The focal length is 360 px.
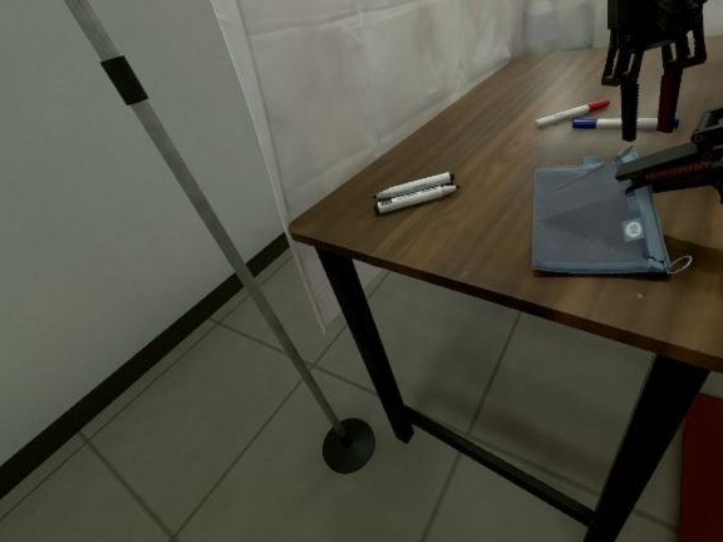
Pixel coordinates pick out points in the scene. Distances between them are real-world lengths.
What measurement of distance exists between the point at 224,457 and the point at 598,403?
112.3cm

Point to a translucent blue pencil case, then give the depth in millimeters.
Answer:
(588, 241), 381 millimeters

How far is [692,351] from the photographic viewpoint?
27.1 centimetres

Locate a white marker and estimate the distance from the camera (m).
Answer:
[427, 181], 0.577 m

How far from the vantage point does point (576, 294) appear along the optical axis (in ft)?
1.122

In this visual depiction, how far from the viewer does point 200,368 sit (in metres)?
1.501

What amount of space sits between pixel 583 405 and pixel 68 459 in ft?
5.556

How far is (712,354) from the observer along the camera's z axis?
262 mm

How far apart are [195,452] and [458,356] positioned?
913 mm

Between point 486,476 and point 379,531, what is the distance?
298 mm

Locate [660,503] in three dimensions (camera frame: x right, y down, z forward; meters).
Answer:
(0.669, 0.519, 0.759)

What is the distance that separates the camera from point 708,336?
273 millimetres

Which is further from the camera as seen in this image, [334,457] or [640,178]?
[334,457]

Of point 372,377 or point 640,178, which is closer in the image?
point 640,178

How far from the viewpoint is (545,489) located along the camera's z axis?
691 mm

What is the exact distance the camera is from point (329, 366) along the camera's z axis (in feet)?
4.333

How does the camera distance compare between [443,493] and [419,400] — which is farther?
[419,400]

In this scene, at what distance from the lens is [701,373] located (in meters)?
0.308

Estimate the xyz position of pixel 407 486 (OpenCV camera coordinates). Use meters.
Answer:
(0.124, 0.566, 0.941)
